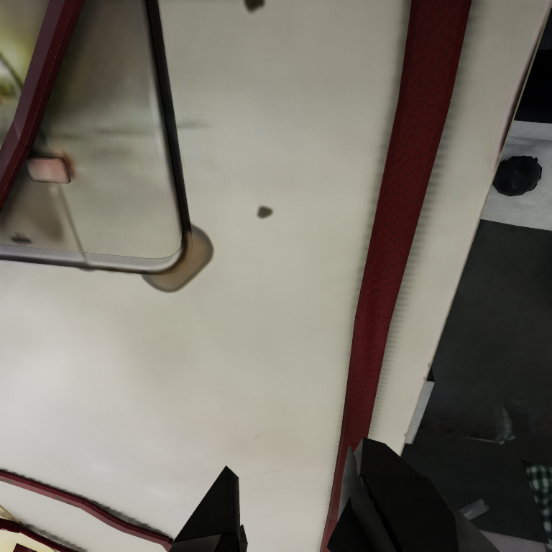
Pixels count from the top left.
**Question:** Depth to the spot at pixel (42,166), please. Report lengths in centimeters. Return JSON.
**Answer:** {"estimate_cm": 14.5}

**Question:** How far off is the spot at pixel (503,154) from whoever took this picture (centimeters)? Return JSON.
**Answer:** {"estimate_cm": 40.6}

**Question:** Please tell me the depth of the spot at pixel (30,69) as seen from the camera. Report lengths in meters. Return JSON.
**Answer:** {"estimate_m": 0.124}

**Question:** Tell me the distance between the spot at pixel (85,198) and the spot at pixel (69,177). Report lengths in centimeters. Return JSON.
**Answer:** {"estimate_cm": 1.0}

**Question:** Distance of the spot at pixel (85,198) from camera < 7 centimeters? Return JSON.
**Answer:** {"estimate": false}

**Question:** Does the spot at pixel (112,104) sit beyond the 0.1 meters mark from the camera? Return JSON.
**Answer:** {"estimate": true}

